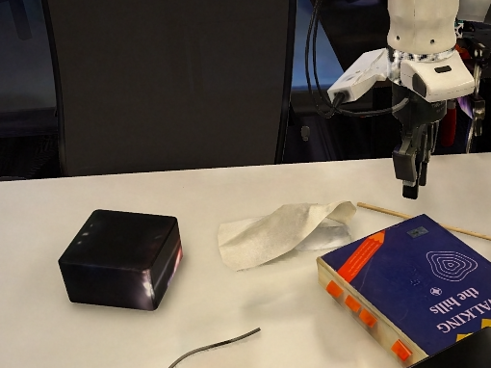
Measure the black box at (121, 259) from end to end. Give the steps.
Actual size ≈ 14.7 cm
Endpoints: (62, 253), (177, 265)
Apparent size = √((177 − 62)² + (265 − 253)²) = 116 px
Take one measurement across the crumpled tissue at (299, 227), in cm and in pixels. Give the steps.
Actual size ≈ 19.7 cm
Endpoints: (218, 247), (354, 215)
Apparent size = √((354 − 218)² + (247 − 215)²) = 140 px
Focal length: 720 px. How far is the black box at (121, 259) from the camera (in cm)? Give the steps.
Distance = focal length × actual size ÷ apparent size = 720 × 14.7 ÷ 116 = 91.2 cm
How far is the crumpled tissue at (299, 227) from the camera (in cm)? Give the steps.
Distance = focal length × actual size ÷ apparent size = 720 × 19.7 ÷ 140 = 101.3 cm
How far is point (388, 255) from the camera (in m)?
0.94
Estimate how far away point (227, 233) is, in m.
1.03
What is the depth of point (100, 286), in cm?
89.4
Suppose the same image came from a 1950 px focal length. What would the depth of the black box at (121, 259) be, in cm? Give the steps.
Distance = focal length × actual size ÷ apparent size = 1950 × 14.7 ÷ 116 = 247.1 cm
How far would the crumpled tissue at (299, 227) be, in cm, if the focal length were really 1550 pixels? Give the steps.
Distance = focal length × actual size ÷ apparent size = 1550 × 19.7 ÷ 140 = 218.1 cm
